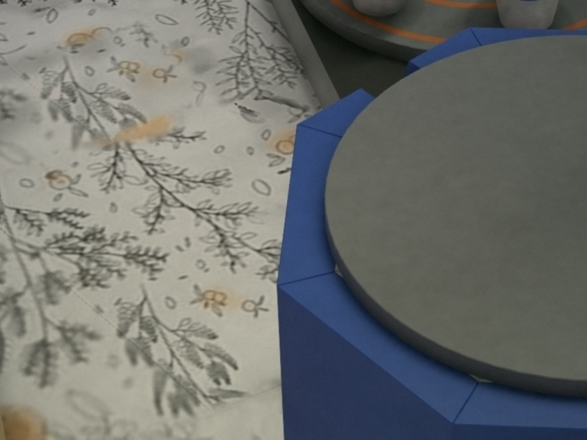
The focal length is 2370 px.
Question: Work out how far the spot at (x=323, y=425) is from the camera's viewpoint.
a: 48.6 inches
b: 28.5 inches
c: 82.9 inches
d: 16.7 inches
Answer: b

Question: Camera distance of the spot at (x=527, y=291)?
a: 201.0 inches
b: 103.2 inches
c: 53.0 inches
d: 27.2 inches
Answer: d

Question: In three-dimensional space, how far apart are the spot at (x=356, y=170) and the spot at (x=453, y=100)?
a: 1.1 inches
b: 1.8 inches
c: 3.2 inches
Answer: b

